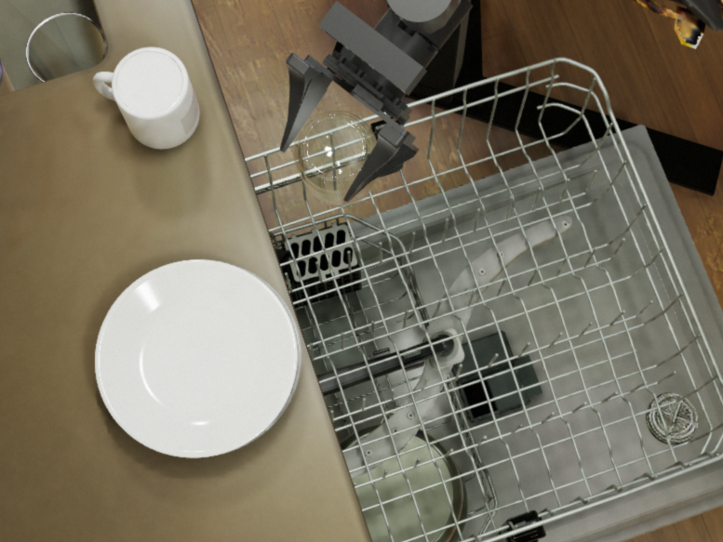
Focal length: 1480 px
* **z offset the dishwasher rack at [449, 311] from the white plate at [204, 375]:** 0.40 meters
* **Euclidean distance the dishwasher rack at [449, 311] to the spot at pixel [133, 190]:** 0.50 meters
* **line length the white mug at [157, 114] to the white plate at [204, 375]:** 0.27 meters
* **deeper of the spot at pixel [403, 462] and the spot at pixel [228, 383]:** the spot at pixel [403, 462]
* **the spot at pixel [495, 403] camera distance:** 2.23 meters
* **the white mug at [157, 114] depth:** 1.50 meters
